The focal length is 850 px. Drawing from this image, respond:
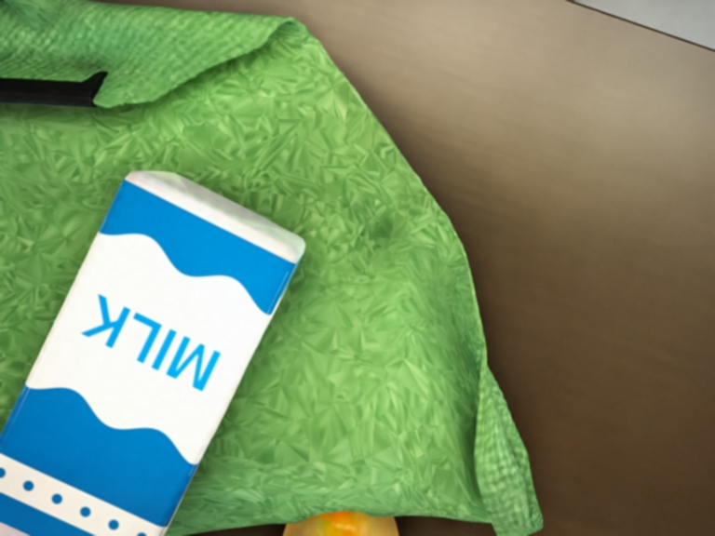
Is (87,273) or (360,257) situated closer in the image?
(87,273)

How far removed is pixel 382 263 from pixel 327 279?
13 millimetres

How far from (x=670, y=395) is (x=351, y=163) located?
0.102 metres

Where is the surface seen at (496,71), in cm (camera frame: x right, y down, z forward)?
(3.4, -4.9, 21.0)

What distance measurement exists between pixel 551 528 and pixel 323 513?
0.211 ft

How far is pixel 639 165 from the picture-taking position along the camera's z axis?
21.3cm

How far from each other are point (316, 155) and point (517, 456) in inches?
3.35

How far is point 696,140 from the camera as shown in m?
0.213

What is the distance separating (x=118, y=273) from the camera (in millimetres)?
167

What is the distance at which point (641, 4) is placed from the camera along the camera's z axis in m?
0.915

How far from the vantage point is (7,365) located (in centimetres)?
19.7

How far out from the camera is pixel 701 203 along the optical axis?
21.5 cm

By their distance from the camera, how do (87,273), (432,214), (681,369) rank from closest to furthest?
(87,273)
(432,214)
(681,369)

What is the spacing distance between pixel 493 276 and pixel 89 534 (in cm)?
11.2

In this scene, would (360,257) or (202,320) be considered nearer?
(202,320)

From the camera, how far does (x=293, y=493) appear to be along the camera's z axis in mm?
195

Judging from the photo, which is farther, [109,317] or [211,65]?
[211,65]

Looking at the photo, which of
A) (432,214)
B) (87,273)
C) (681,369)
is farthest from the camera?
(681,369)

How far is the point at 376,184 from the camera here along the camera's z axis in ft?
0.650

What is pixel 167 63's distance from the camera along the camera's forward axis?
0.655 ft

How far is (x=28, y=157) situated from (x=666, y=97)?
0.518 ft

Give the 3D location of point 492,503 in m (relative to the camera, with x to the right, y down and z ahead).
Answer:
(0.030, 0.053, 0.190)

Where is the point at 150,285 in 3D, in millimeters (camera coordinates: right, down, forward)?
(-41, 3, 167)
